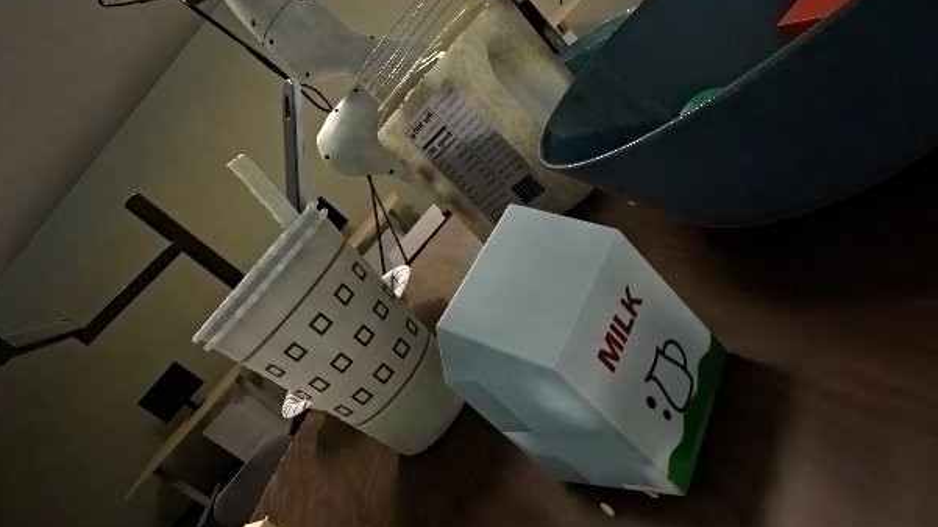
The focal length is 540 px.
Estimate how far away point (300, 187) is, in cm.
25.0
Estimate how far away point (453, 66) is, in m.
0.303
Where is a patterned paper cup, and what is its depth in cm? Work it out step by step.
Pixel: (355, 323)
Edges: (265, 279), (443, 433)
Apparent size = sqrt((443 - 265)**2 + (433 - 279)**2) = 235 px
Physical size ~ 11.4 cm
Distance from the camera = focal length * physical size / apparent size = 540 * 11.4 / 235 = 26.2 cm
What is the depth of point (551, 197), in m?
0.339
